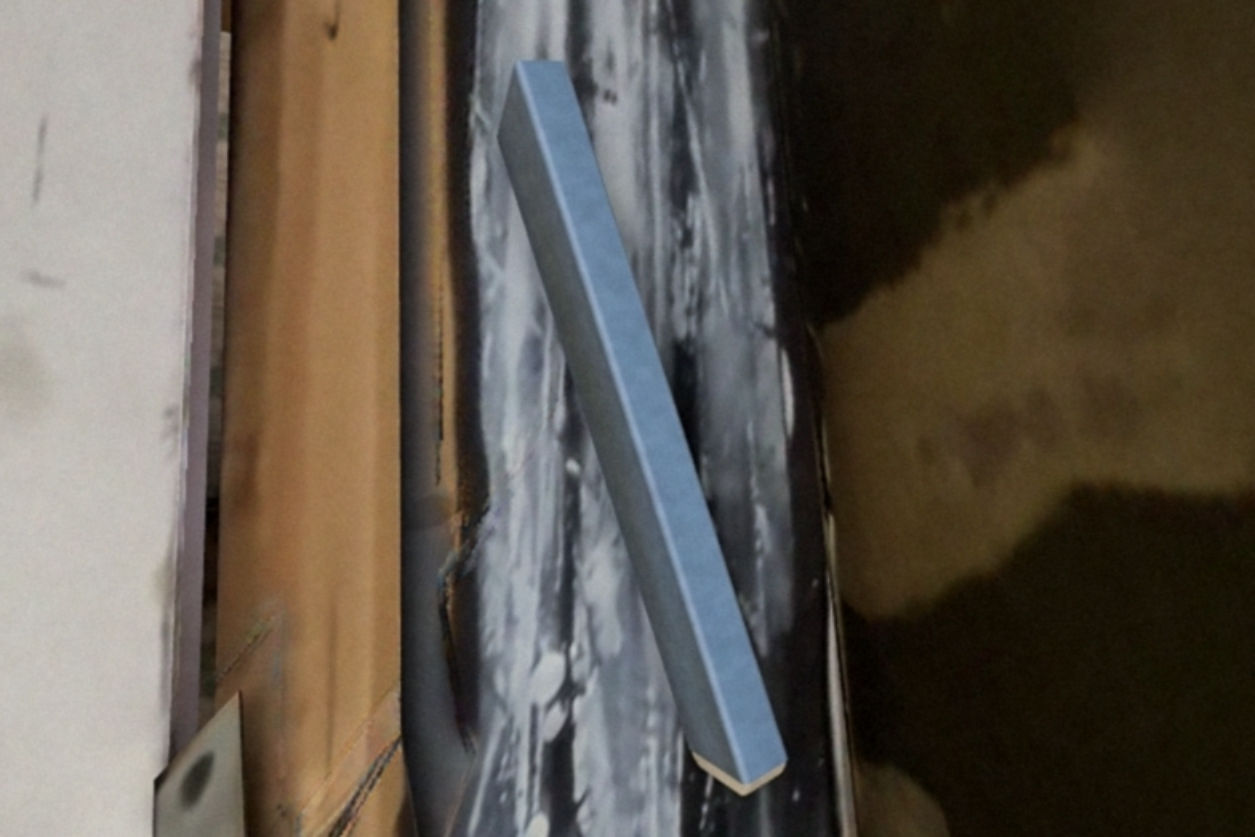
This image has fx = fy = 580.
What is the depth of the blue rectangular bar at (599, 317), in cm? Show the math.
Actual span ≈ 22.1 cm
Edges: (518, 61), (750, 791)
Span in pixels = √((750 − 518)² + (791 − 61)²) = 766 px
Depth = focal length × actual span / span in pixels = 580 × 22.1 / 766 = 16.7 cm
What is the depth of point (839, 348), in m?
0.233
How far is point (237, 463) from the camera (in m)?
0.141
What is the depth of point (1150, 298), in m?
0.138
